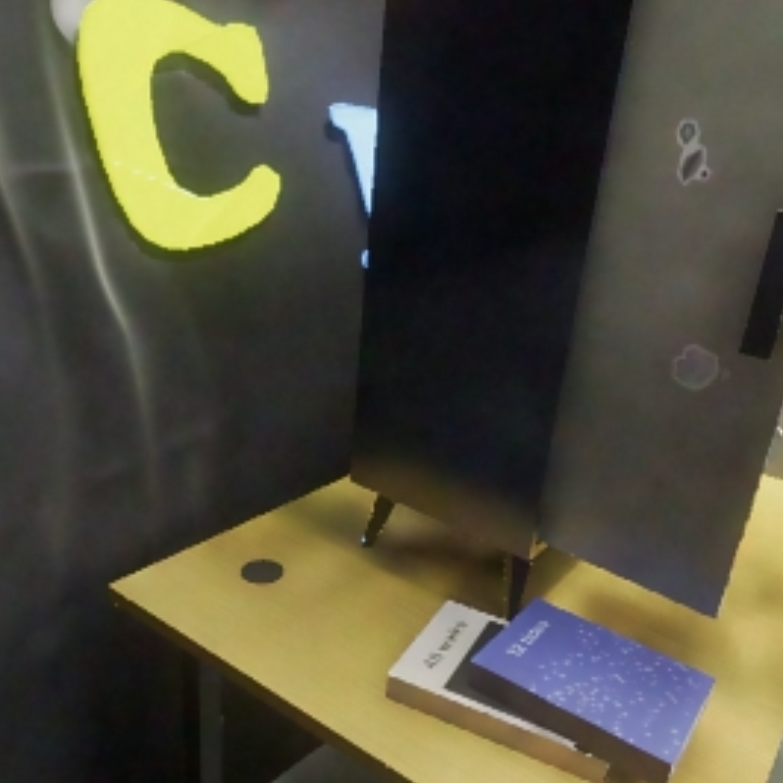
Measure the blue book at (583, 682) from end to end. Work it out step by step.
Real span ≈ 24.3 cm
Endpoints: (494, 638), (691, 736)
Span in the image = √((691 − 494)² + (736 − 638)²) = 220 px
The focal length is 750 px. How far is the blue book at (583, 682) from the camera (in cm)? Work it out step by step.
Distance = focal length × real span / span in the image = 750 × 24.3 / 220 = 82.8 cm
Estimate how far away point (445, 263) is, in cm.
94.1
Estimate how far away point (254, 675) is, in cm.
89.9
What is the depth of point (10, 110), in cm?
84.5
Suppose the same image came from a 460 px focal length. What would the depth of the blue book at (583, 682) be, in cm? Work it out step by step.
Distance = focal length × real span / span in the image = 460 × 24.3 / 220 = 50.8 cm
